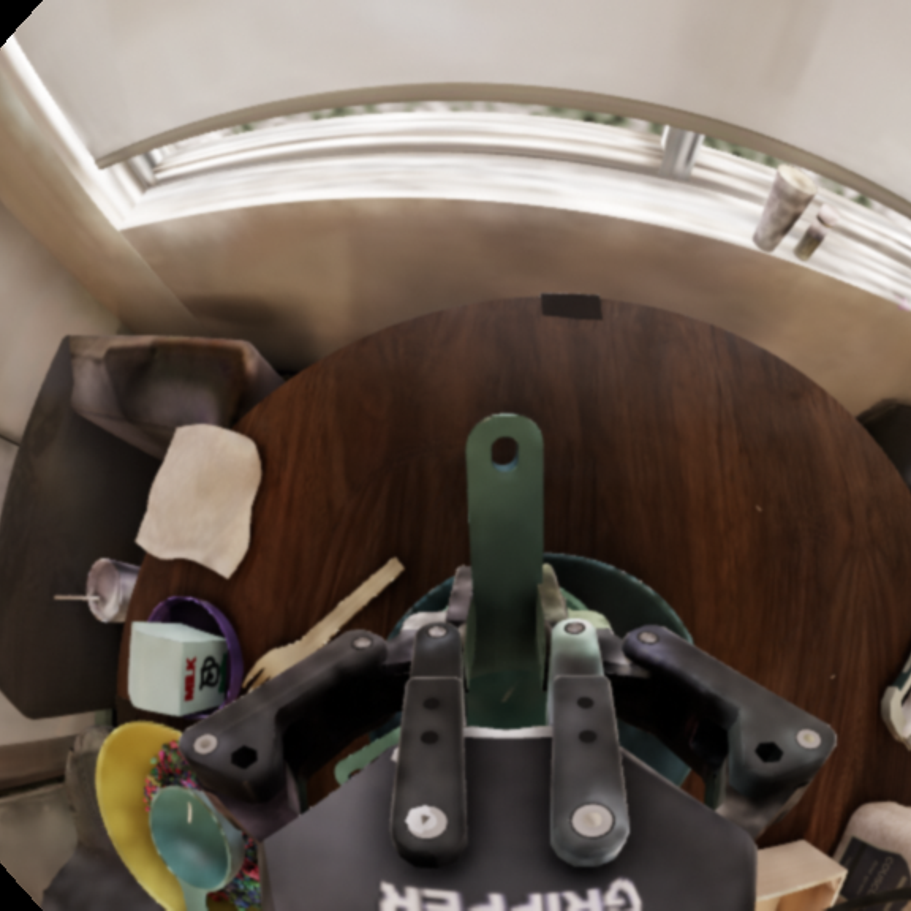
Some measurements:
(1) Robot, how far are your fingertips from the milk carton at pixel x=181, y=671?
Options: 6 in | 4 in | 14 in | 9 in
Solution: 9 in
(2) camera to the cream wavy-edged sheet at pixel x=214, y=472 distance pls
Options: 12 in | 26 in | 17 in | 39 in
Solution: 12 in
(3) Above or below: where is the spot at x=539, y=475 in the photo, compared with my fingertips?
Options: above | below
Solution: above
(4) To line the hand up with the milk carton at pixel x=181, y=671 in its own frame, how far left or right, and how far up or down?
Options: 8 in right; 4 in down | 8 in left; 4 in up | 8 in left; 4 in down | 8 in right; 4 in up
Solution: 8 in left; 4 in down
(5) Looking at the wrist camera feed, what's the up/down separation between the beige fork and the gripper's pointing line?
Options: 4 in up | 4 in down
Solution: 4 in down
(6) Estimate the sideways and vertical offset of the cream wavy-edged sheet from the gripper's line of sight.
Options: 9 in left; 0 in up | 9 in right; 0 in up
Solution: 9 in left; 0 in up
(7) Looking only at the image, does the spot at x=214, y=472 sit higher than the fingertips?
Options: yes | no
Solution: yes
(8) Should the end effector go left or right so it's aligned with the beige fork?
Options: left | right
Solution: left
